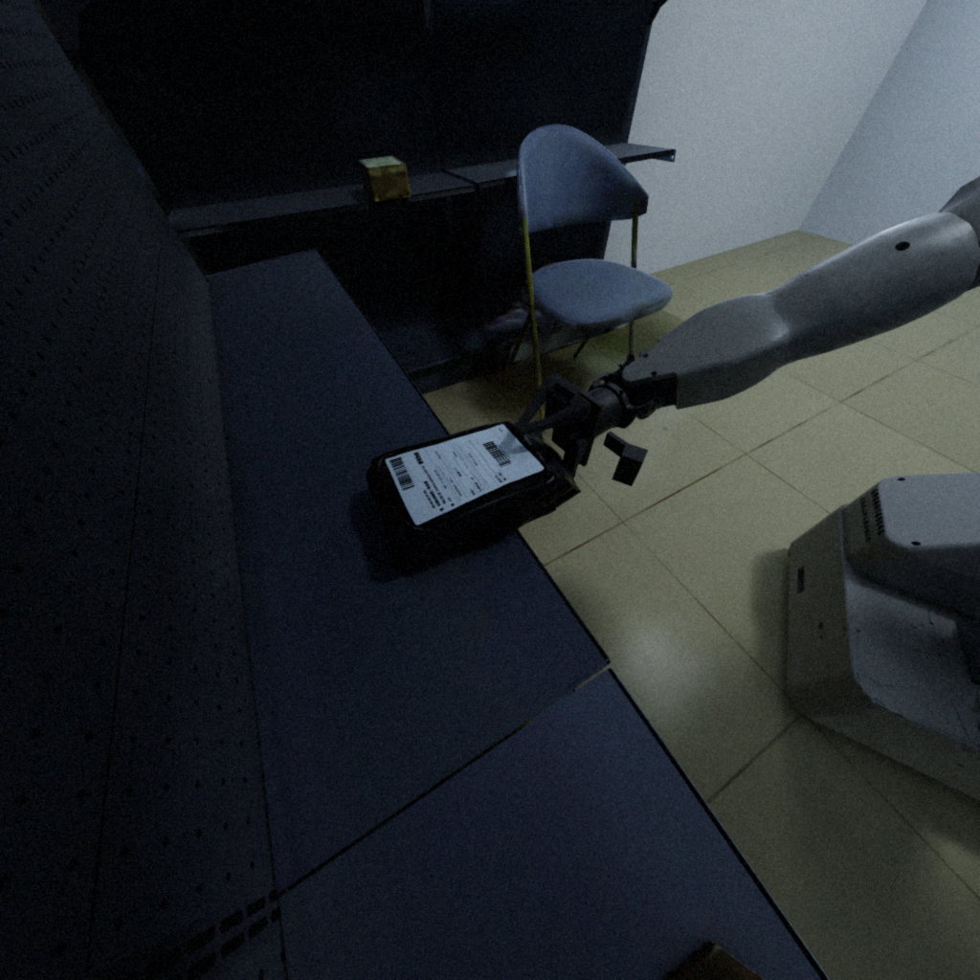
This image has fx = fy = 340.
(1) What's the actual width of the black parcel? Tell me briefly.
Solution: Edge to edge, the black parcel spans 14.1 centimetres.
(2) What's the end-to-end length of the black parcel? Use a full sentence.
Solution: Measured along its longest side, the black parcel is about 22.3 centimetres.
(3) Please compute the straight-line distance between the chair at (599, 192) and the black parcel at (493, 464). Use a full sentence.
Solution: The estimated distance from the black parcel at (493, 464) to the chair at (599, 192) is 131.8 centimetres.
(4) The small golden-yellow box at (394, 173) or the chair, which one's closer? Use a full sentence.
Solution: Of the chair and the small golden-yellow box at (394, 173), nearest the camera position is the small golden-yellow box.
